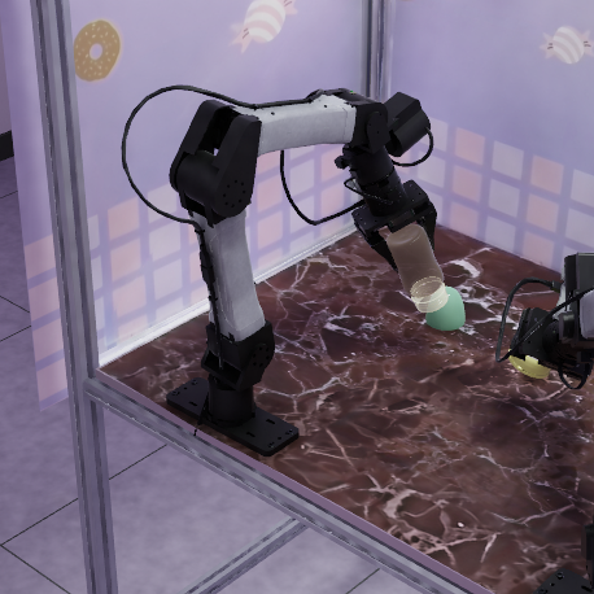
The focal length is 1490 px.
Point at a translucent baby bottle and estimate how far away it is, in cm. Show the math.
Location: (413, 267)
Endpoints: (399, 277), (437, 261)
Size in pixels = sqrt((437 - 399)^2 + (277 - 261)^2) = 41 px
True size: about 5.8 cm
Distance = focal length * true size / size in pixels = 1490 * 5.8 / 41 = 210.8 cm
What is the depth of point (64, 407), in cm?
338.9
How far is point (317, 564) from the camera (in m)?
2.938
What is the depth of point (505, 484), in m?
1.955
